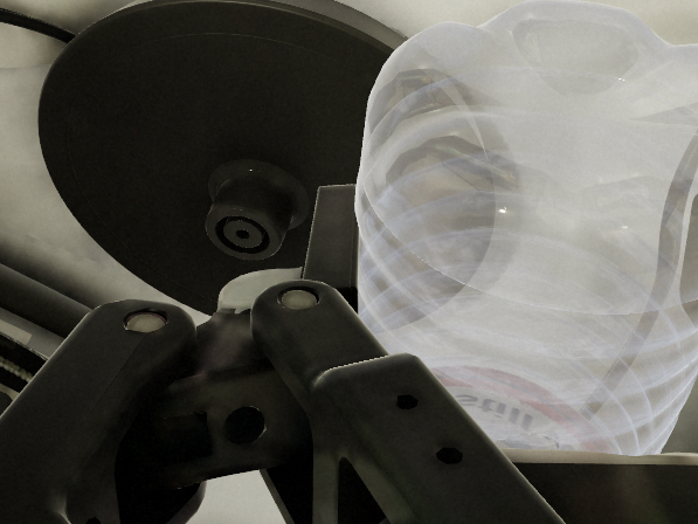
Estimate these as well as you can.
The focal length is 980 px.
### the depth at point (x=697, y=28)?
24.8 centimetres.

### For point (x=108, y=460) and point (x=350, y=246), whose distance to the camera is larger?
Point (x=350, y=246).

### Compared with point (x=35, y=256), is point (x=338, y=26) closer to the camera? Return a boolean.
True

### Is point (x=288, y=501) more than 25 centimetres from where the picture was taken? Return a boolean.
False

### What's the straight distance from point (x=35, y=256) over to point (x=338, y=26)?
19.1 centimetres.

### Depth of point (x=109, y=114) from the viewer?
28.8 centimetres.

